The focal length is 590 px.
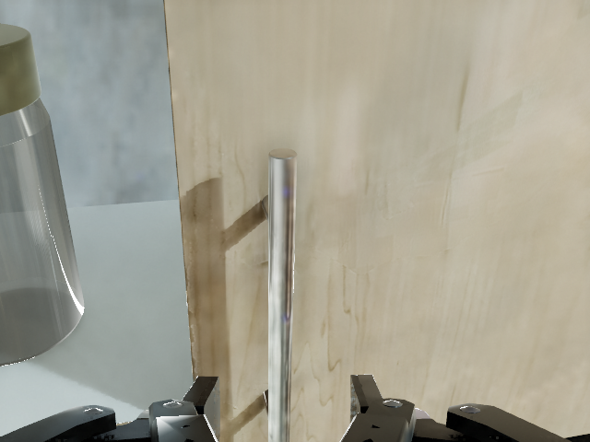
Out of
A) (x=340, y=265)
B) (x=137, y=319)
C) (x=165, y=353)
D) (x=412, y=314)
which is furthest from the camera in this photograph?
(x=137, y=319)

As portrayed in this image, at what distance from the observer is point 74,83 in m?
0.55

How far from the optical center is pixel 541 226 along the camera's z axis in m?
0.33

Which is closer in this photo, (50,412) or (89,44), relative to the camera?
(50,412)

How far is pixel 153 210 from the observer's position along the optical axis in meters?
0.60

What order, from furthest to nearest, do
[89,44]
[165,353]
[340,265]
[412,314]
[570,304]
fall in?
[89,44]
[165,353]
[570,304]
[412,314]
[340,265]

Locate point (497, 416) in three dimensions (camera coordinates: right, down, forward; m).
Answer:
(0.049, 0.047, 0.140)

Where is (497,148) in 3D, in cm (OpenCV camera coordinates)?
(10.4, -3.7, 30.1)

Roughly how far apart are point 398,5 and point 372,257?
5.08 inches

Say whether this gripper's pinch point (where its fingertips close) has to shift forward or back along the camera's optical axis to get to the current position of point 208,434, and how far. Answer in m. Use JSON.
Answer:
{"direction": "back", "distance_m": 0.080}

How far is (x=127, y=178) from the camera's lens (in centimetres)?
60.0

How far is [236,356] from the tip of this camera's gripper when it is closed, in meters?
0.14

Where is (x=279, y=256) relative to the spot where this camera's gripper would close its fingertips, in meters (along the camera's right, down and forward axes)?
(-0.004, -0.046, 0.067)

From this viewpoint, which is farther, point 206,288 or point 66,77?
point 66,77

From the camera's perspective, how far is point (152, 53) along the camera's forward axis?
1.799 feet

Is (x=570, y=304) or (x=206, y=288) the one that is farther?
(x=570, y=304)

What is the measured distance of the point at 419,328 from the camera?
34.9cm

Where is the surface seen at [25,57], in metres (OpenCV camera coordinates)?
(-0.156, -0.095, 0.339)

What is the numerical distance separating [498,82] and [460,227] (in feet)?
0.26

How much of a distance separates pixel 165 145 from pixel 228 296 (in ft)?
1.06

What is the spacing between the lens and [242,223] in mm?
289

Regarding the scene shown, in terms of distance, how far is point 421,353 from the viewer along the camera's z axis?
1.181 feet

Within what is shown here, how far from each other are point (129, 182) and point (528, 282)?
40.7 cm

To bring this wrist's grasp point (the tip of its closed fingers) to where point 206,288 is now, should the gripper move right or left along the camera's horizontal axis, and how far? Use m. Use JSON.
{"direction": "left", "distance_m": 0.042}

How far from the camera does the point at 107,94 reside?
0.56m

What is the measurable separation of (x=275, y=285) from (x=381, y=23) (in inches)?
5.00
